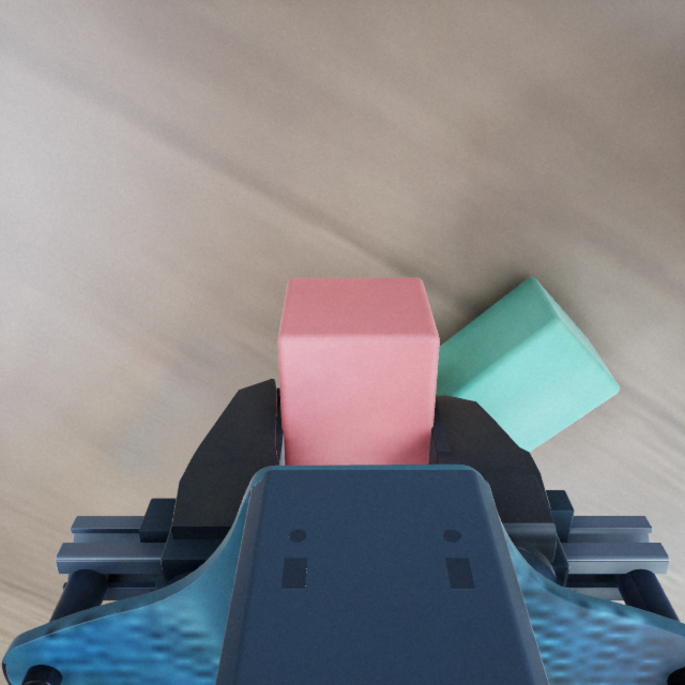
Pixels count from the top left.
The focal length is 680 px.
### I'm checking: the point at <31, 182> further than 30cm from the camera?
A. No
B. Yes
A.

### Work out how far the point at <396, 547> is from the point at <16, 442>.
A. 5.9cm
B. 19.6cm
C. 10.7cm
B.

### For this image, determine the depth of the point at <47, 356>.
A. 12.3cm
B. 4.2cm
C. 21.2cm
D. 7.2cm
C.

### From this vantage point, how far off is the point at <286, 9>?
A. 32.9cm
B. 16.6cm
B.

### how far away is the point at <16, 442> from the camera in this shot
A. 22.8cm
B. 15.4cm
A.

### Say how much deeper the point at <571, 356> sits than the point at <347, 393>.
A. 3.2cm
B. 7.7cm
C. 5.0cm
C.

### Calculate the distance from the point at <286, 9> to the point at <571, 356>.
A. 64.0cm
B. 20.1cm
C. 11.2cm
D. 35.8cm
C.

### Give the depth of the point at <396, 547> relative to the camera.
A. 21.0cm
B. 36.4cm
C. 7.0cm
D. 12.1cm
C.

